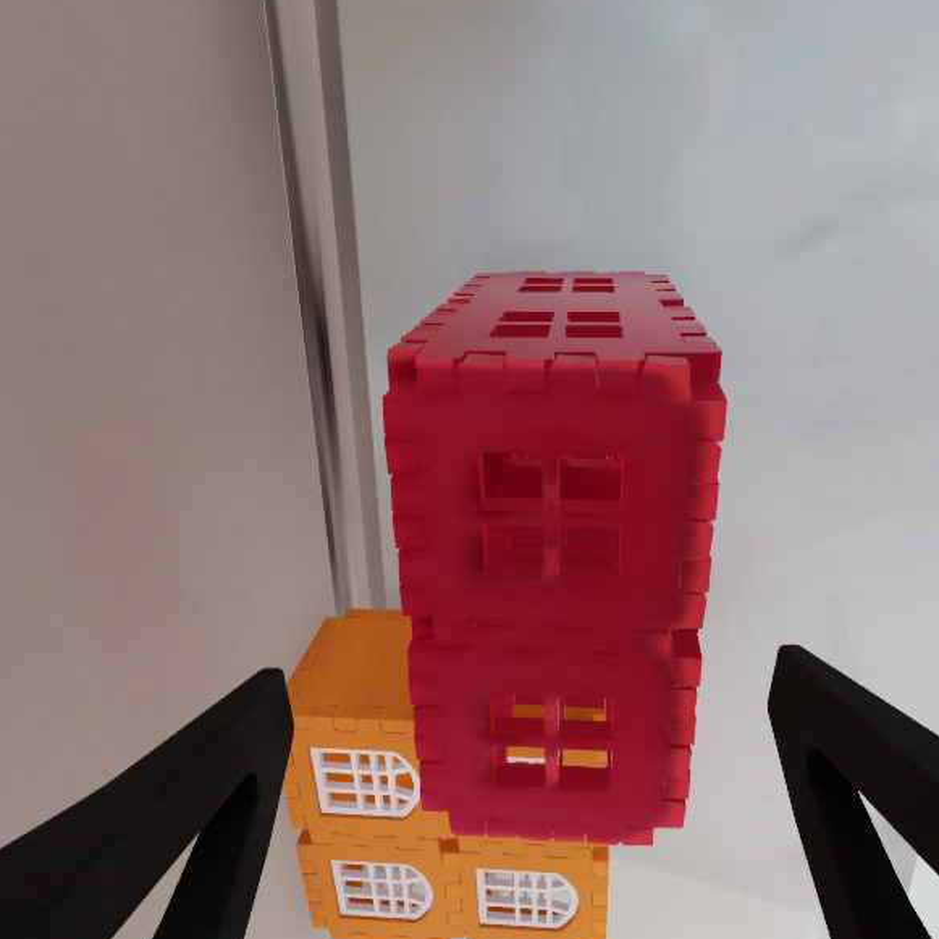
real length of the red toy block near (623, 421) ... 12.7cm.
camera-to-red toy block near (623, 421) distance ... 10.3cm.
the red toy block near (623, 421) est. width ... 5.2cm.
